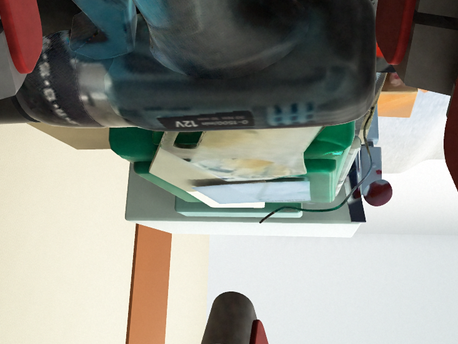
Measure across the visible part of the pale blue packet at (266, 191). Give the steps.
Actual size ~ 15.5 cm
Endpoints: (203, 194), (309, 190)
Size in pixels = sqrt((309 - 203)**2 + (194 - 190)**2) = 106 px
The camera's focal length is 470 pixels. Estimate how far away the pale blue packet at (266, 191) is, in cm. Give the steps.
Distance from the camera = focal length * actual size / size in pixels = 470 * 15.5 / 106 = 68.7 cm
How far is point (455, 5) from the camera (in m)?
0.103
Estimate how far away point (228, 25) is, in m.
0.157
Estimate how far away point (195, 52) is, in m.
0.169
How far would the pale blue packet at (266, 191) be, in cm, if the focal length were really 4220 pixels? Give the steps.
Distance from the camera = focal length * actual size / size in pixels = 4220 * 15.5 / 106 = 617.1 cm
